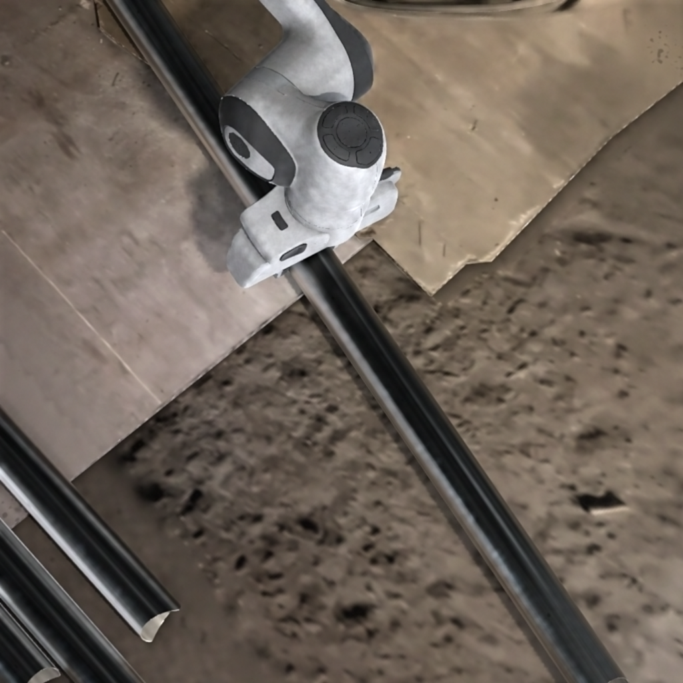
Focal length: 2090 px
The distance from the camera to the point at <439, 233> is 2.4 m.
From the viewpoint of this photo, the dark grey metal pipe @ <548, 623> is 2.2 m away.
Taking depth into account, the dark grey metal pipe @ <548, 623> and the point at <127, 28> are 0.8 m apart.
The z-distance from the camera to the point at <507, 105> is 2.5 m.
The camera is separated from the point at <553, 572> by 2.2 m.
